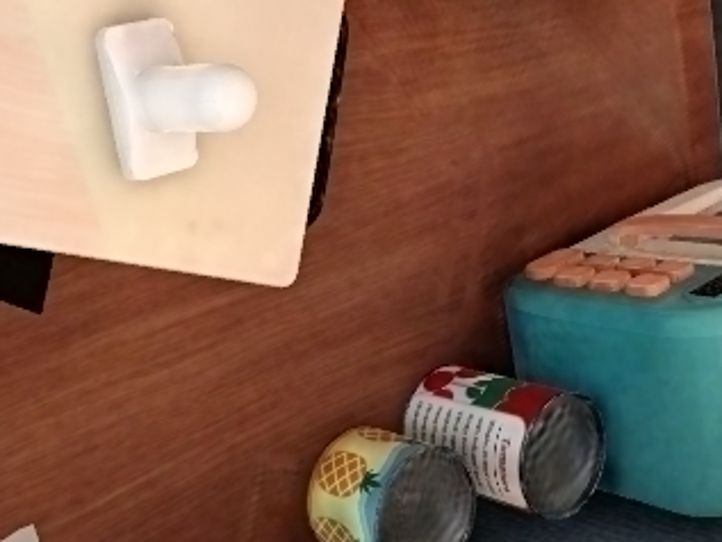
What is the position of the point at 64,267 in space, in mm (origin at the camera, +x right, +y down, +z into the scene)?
(-119, -1, 479)

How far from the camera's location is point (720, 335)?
547mm

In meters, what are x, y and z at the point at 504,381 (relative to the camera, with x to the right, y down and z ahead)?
(0.070, 0.054, 0.595)

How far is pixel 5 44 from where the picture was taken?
349mm

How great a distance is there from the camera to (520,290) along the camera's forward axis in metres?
0.627

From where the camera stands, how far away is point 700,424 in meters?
0.562

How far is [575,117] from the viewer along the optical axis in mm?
681

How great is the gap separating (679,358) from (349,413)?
0.517 feet

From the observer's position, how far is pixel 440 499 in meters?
0.566

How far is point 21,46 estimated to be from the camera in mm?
352

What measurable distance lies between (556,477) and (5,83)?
1.111 feet

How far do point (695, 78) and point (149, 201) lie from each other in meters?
0.470

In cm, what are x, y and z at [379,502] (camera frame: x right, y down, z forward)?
(0.8, 10.3, 53.8)

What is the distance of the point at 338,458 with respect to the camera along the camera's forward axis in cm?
56.9

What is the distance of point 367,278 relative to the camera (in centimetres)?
58.9

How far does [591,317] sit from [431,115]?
128 mm

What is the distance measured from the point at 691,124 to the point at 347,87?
28.2 centimetres

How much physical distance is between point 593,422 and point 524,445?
0.055 m
